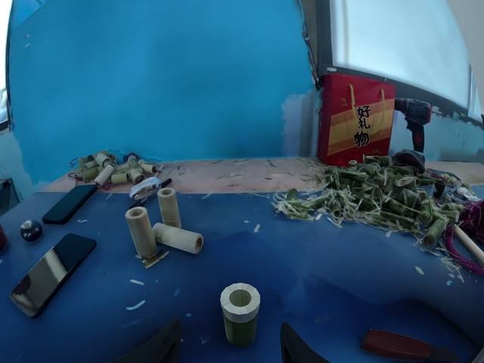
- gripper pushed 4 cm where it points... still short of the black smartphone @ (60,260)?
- Yes.
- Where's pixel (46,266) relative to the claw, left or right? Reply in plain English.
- Pretty sure it's left.
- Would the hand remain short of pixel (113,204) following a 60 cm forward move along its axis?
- No.
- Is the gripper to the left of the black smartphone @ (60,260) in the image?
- No.
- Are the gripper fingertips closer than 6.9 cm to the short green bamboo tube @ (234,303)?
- Yes.
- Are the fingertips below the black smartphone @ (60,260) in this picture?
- Yes.
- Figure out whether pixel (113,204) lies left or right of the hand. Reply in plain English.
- That's left.
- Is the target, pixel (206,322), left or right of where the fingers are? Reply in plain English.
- Going by the photo, left.
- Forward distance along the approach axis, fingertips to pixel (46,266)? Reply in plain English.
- About 7.1 cm along the axis.
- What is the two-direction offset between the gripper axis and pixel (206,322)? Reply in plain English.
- The sideways and vertical offset from the gripper's axis to pixel (206,322) is 2.6 cm left and 5.4 cm down.
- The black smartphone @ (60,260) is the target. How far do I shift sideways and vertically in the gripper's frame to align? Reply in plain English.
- The gripper should go 24.2 cm left and 3.9 cm down.
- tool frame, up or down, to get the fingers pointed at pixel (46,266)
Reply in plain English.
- In the tool frame, pointing straight at pixel (46,266) requires the gripper to move down.
